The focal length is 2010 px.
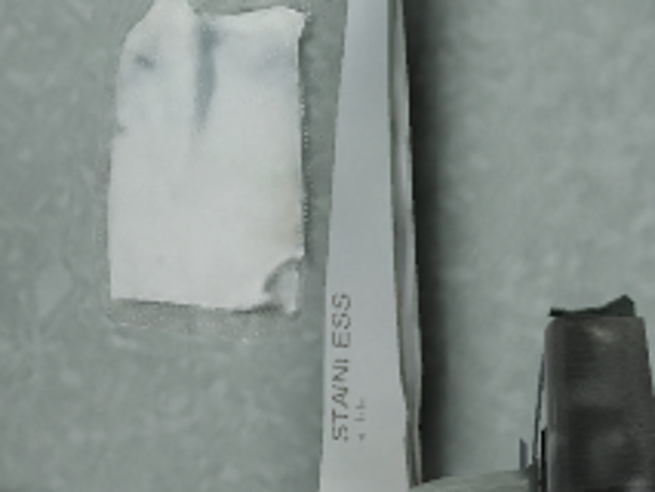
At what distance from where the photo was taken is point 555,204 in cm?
24.1

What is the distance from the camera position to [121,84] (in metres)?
0.253

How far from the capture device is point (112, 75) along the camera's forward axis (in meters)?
0.253

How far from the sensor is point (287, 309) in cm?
25.7

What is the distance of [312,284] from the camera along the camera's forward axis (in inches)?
10.01

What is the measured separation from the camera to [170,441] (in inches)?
10.57

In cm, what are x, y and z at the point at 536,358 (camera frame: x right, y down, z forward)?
(2.6, 1.4, 24.8)

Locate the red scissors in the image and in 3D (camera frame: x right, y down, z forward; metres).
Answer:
(361, 229), at (0.004, -0.002, 0.242)

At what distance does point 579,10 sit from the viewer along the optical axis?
0.232m

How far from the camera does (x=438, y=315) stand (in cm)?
25.0
